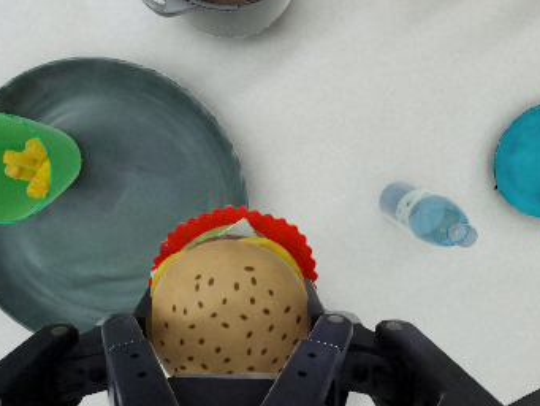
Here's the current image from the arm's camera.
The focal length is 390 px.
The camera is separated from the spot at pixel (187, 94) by 29.7 cm.
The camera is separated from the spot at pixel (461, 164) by 35.5 cm.
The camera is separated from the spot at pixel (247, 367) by 14.4 cm.
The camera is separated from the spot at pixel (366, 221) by 36.2 cm.
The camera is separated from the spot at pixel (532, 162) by 35.3 cm.
